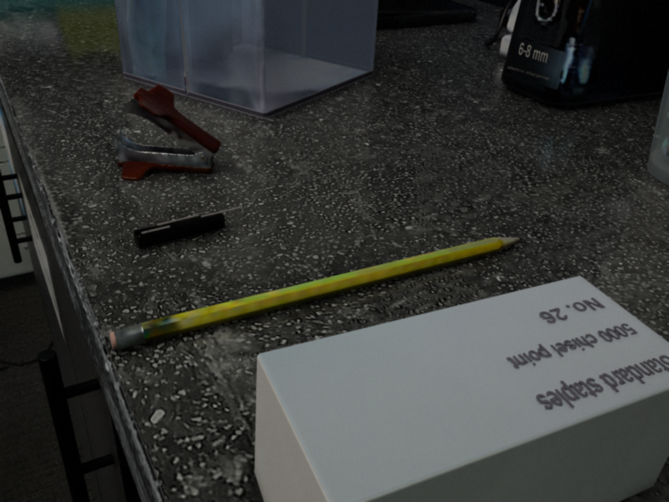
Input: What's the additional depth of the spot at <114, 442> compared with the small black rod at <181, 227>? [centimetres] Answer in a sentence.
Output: Relative to the small black rod at <181, 227>, the spot at <114, 442> is further back by 15.0 centimetres.
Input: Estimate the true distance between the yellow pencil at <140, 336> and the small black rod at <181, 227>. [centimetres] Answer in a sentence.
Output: The actual distance between the yellow pencil at <140, 336> and the small black rod at <181, 227> is close to 7.9 centimetres.
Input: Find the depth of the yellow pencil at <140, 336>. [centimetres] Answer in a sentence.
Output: The yellow pencil at <140, 336> lies at roughly 23.6 centimetres from the camera.
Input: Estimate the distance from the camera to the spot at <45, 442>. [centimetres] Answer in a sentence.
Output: In camera coordinates, the spot at <45, 442> has a depth of 128.5 centimetres.
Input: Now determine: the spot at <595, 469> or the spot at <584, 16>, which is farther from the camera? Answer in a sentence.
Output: Of the spot at <595, 469> and the spot at <584, 16>, the more distant from the viewpoint is the spot at <584, 16>.
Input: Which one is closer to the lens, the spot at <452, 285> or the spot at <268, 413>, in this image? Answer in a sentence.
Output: Depth-wise, of the spot at <452, 285> and the spot at <268, 413>, the nearer is the spot at <268, 413>.
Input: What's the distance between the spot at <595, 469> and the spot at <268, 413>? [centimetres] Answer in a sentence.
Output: Going straight from the spot at <595, 469> to the spot at <268, 413> covers 8.8 centimetres.
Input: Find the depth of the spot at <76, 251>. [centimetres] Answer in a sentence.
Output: The distance between the lens and the spot at <76, 251> is 29.4 centimetres.
